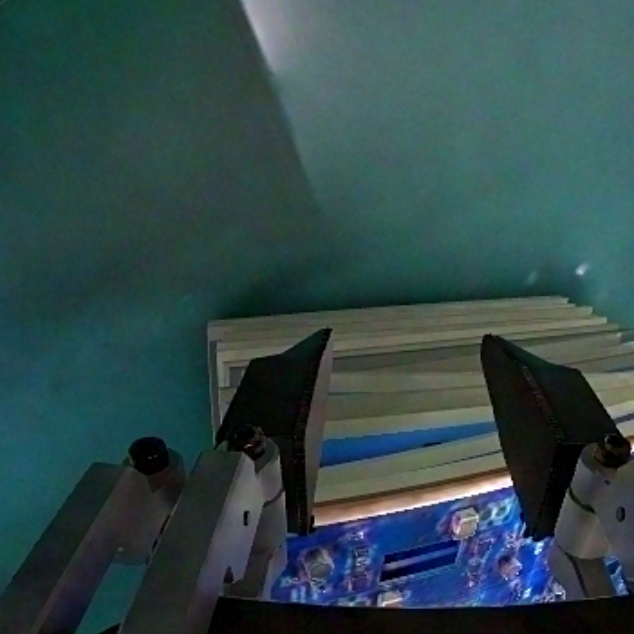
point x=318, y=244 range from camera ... 200mm.
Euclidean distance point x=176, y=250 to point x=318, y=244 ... 54mm.
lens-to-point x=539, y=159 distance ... 213mm.
